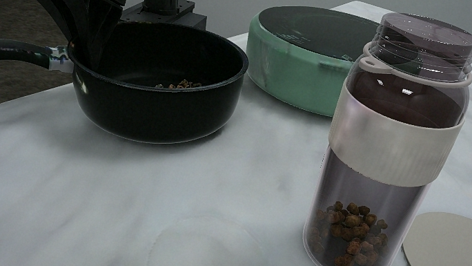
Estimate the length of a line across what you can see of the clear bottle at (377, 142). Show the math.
Physical size ≈ 7.8 cm
Edges: (329, 128), (445, 163)
Size in the image = √((445 - 329)² + (163 - 128)²) = 121 px
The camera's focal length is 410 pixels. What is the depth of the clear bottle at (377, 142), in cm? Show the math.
Depth = focal length · physical size / size in the image = 410 · 7.8 / 121 = 26.4 cm
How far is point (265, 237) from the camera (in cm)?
34.6
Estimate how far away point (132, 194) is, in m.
0.362
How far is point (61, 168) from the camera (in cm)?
37.5
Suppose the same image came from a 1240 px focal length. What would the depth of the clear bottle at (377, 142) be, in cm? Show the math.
Depth = focal length · physical size / size in the image = 1240 · 7.8 / 121 = 79.9 cm
